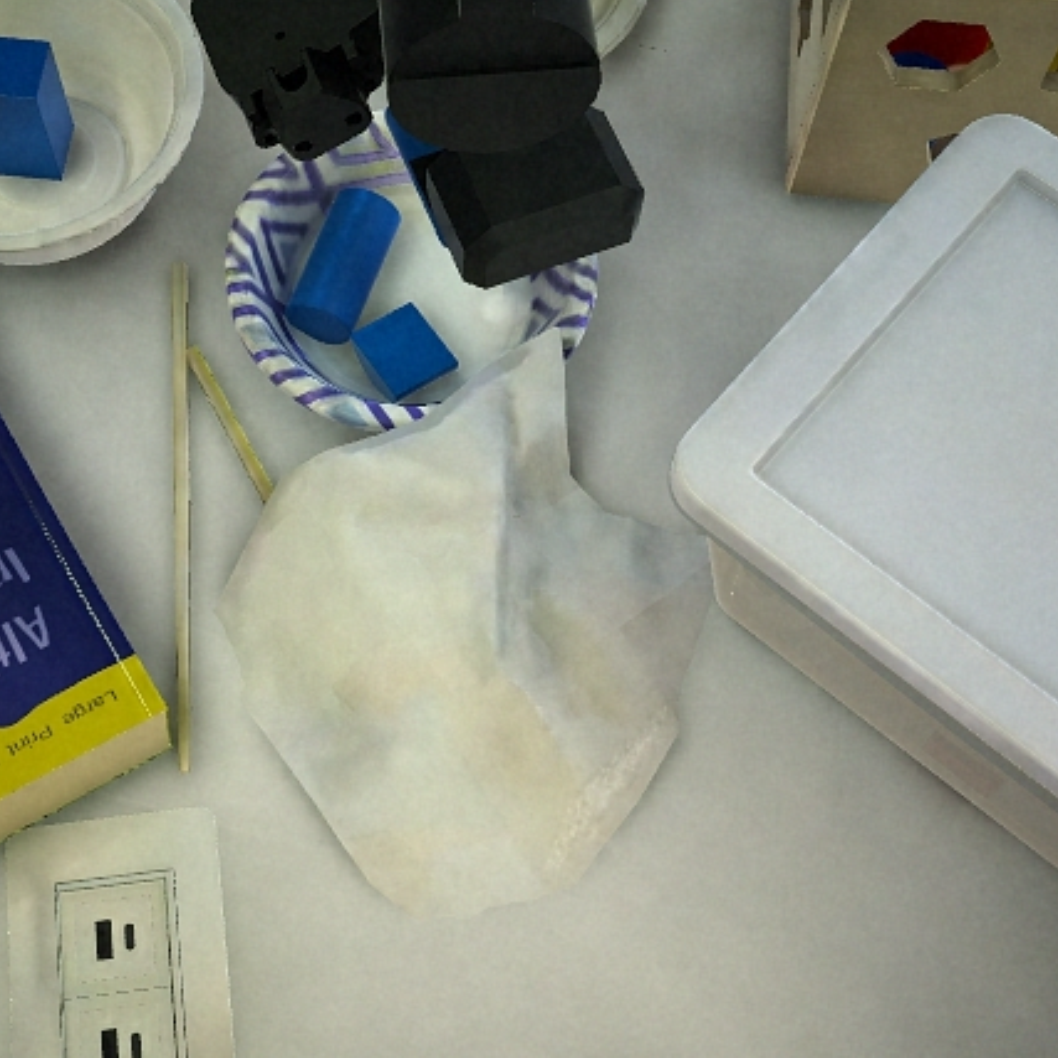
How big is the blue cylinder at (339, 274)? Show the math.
Physical size ~ 6.5 cm
Endpoints: (312, 336), (376, 193)
Apparent size = sqrt((376 - 312)**2 + (336 - 193)**2) = 157 px
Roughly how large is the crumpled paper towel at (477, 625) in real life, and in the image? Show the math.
Physical size ~ 17.4 cm
Endpoints: (350, 444), (619, 827)
Apparent size = sqrt((619 - 350)**2 + (827 - 444)**2) = 468 px
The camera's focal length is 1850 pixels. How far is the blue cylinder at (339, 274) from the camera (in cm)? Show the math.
Distance from the camera = focal length * physical size / apparent size = 1850 * 6.5 / 157 = 76.6 cm
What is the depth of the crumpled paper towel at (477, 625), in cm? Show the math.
Distance from the camera = focal length * physical size / apparent size = 1850 * 17.4 / 468 = 68.8 cm
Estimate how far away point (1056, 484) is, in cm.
60.6
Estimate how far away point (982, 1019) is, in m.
0.650
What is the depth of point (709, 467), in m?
0.604
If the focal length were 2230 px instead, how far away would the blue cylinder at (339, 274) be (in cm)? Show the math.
Distance from the camera = focal length * physical size / apparent size = 2230 * 6.5 / 157 = 92.3 cm
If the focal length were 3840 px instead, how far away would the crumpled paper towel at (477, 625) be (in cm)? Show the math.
Distance from the camera = focal length * physical size / apparent size = 3840 * 17.4 / 468 = 142.8 cm
